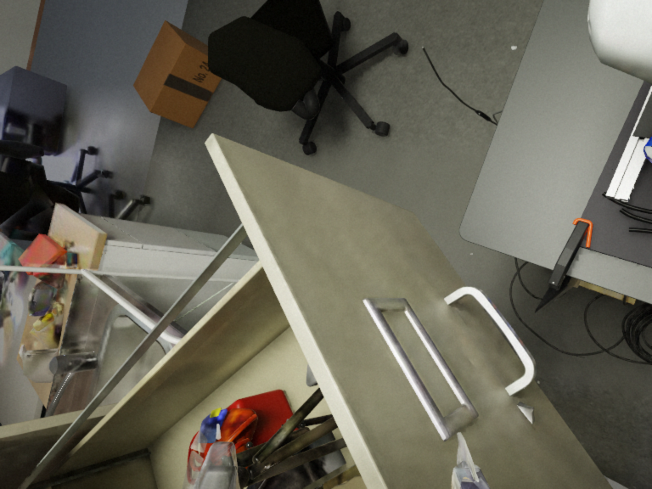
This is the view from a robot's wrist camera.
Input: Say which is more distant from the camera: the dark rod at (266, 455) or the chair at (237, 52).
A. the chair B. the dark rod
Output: A.
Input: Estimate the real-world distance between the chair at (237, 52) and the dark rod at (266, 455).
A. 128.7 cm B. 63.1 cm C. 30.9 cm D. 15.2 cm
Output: A.
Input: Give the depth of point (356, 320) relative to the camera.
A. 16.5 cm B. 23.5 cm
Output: B.
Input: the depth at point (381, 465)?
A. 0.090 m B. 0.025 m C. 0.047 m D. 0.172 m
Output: D.
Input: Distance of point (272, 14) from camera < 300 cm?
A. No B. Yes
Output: B.
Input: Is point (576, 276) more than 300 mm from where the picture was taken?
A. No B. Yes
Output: B.
